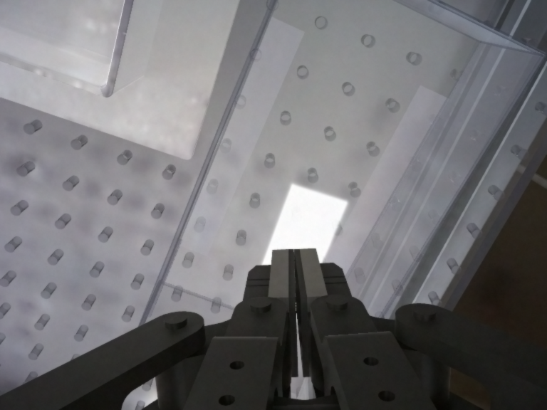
**Question:** Please estimate how far pixel (94, 122) lies ahead of the gripper tips along its pointing axis.
**Answer:** 11.5 centimetres

**Question:** Should the jaws be shifted right to match up with pixel (62, 74)?
**Answer:** No

**Question:** is it lined up with pixel (215, 65) within 3.2 centimetres or not
**Answer:** No

**Question:** Does the end effector need a leftward or rightward shift to align with pixel (94, 122)?
**Answer:** Left

